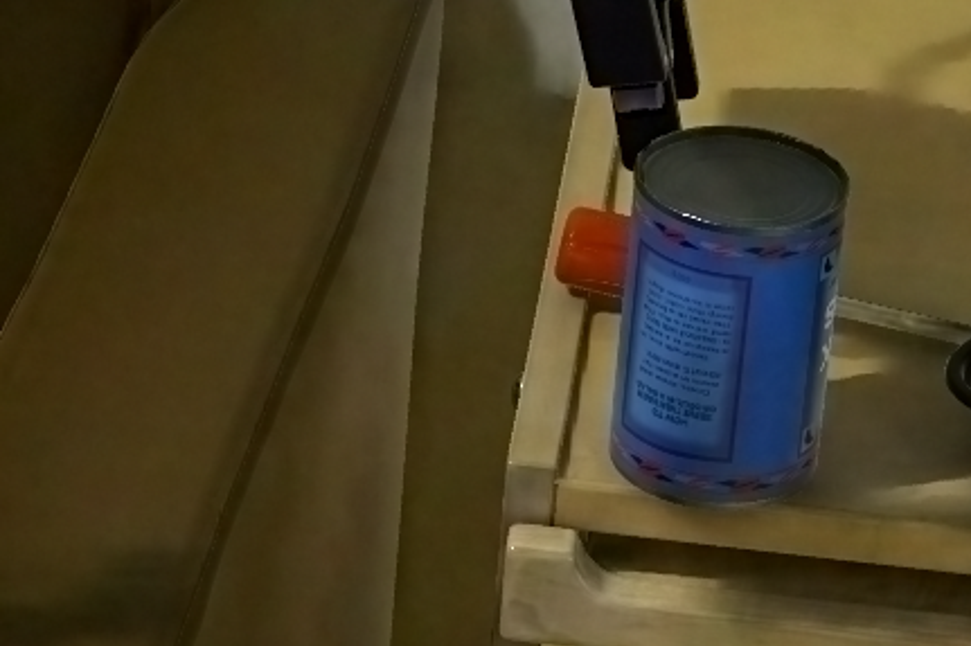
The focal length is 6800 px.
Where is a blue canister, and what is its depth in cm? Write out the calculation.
Pixel: (740, 399)
Endpoints: (705, 508), (748, 126)
Size in the image = sqrt((748 - 705)**2 + (508 - 126)**2) = 384 px
Physical size ~ 13.5 cm
Distance from the camera = focal length * physical size / size in the image = 6800 * 13.5 / 384 = 239.1 cm
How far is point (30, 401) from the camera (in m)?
2.448
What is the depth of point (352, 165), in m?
2.652
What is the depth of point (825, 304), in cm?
235.4
